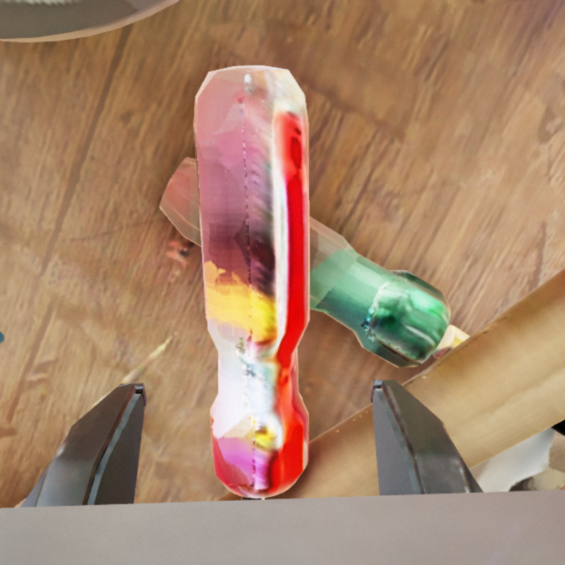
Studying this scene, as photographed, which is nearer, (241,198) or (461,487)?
(461,487)

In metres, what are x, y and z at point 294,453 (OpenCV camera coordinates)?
(0.003, 0.042, 0.153)

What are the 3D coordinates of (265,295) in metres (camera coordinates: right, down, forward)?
(-0.004, 0.003, 0.136)

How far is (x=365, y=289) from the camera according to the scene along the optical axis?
16.1cm

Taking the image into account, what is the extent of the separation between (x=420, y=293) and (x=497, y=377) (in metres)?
0.031

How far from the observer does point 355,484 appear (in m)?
0.156

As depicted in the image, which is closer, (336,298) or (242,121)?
(242,121)

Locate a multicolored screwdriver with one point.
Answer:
[263,247]

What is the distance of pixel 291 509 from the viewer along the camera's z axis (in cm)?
2.1

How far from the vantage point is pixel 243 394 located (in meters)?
0.146

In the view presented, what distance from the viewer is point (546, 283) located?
145 mm

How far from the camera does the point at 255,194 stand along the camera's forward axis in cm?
12.9

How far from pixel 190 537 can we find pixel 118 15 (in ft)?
0.313

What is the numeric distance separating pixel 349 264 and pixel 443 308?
27 mm

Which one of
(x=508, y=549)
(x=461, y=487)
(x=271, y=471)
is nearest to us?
(x=508, y=549)

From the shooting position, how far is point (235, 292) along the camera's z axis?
0.137 meters

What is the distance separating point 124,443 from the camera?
10.8cm

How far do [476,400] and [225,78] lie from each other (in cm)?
9.1
